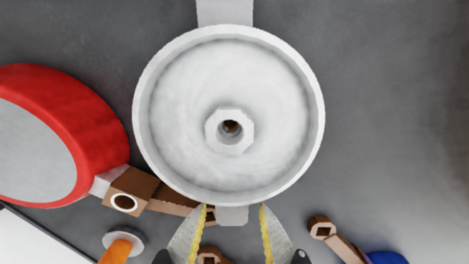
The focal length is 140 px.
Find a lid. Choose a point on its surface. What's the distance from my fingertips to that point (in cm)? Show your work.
Where the fingertips would meet: at (232, 208), depth ≈ 12.4 cm
Lid: at (203, 76), depth ≈ 8.7 cm
Forward = object depth − fingertip depth = 8.7 − 12.4 = -3.7 cm
Right of the fingertips ≈ -1.7 cm
Down from the fingertips ≈ -10.2 cm
Total distance = √(forward² + right² + down²) = √((-3.7)² + (-1.7)² + (-10.2)²) = 11.0 cm
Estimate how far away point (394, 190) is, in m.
0.175
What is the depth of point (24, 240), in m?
0.237
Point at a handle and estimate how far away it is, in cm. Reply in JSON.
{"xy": [334, 241], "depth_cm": 18.7}
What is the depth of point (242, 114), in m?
0.089
